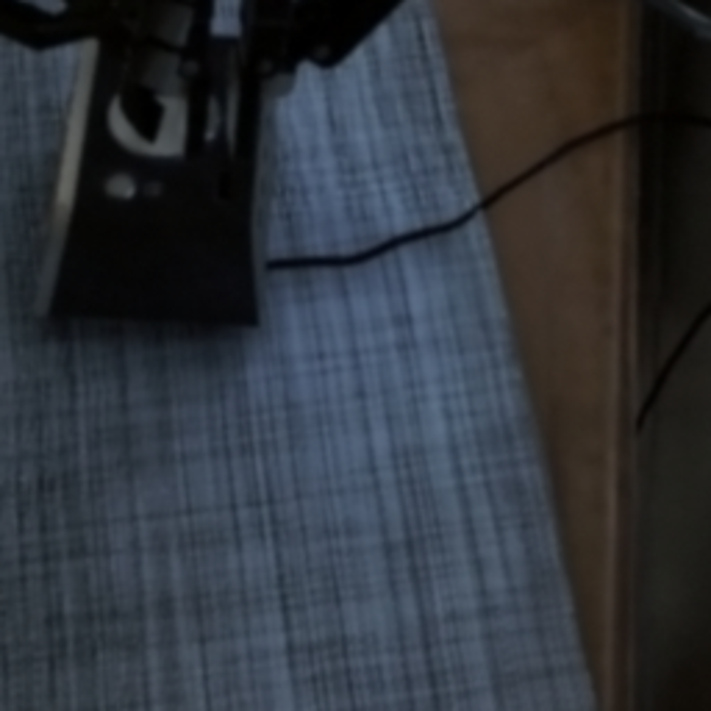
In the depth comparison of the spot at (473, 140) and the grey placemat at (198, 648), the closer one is the grey placemat at (198, 648).
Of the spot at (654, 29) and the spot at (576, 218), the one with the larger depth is the spot at (654, 29).
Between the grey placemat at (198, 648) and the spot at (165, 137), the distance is 181 mm.
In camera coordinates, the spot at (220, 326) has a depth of 783 mm.
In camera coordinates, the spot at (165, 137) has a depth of 747 mm.
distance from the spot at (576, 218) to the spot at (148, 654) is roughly 247 mm
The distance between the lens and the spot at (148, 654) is 701 mm.
